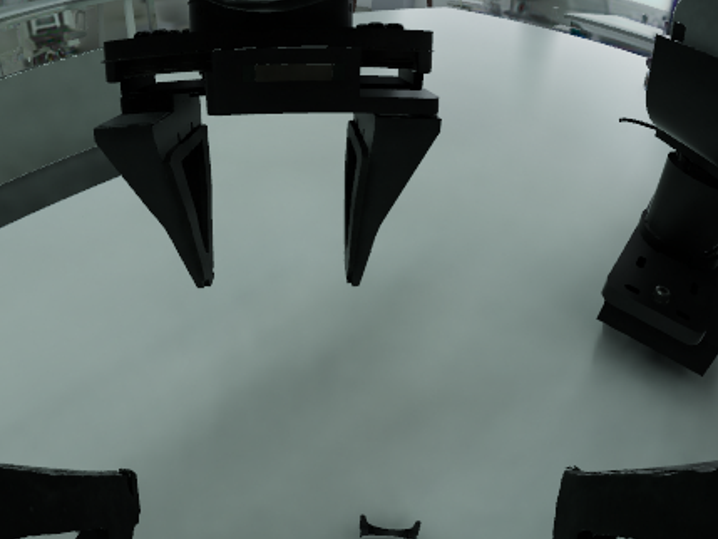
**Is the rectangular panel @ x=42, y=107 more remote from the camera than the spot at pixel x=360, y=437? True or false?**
true

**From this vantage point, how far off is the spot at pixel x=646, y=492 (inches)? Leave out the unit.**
2

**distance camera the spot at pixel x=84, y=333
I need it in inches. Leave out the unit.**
10

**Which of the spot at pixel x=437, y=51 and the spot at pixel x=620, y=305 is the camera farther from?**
spot at pixel x=437, y=51

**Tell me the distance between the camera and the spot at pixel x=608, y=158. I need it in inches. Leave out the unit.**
21

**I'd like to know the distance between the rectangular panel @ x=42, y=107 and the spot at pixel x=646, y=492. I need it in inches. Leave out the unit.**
22

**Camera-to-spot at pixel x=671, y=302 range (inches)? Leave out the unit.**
10

